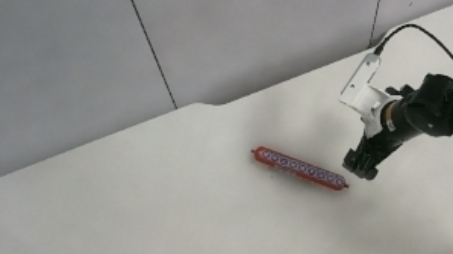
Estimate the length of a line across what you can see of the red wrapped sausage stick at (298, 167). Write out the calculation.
True size: about 17.9 cm
Edge pixels: (251, 150), (348, 186)
Size in pixels = sqrt((348 - 251)^2 + (186 - 150)^2) = 103 px
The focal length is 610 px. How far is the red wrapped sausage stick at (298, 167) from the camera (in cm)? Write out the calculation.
Depth = focal length * true size / size in pixels = 610 * 17.9 / 103 = 106.0 cm
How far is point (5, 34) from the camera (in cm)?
77.0
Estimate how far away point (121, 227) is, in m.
1.03
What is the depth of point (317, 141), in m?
1.09
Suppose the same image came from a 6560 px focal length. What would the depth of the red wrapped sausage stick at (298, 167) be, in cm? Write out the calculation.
Depth = focal length * true size / size in pixels = 6560 * 17.9 / 103 = 1140.0 cm
